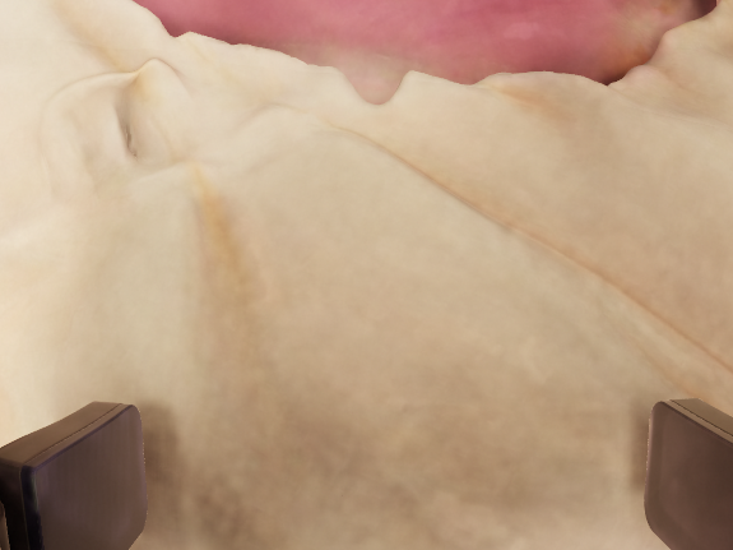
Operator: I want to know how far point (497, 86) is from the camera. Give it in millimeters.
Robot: 130 millimeters.
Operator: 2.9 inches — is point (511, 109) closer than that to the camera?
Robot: Nope.
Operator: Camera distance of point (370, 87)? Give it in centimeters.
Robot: 14 centimeters.
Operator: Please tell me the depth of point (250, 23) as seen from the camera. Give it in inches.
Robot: 6 inches.
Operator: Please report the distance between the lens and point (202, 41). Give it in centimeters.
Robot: 14 centimeters.
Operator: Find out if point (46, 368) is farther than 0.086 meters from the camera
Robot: Yep.
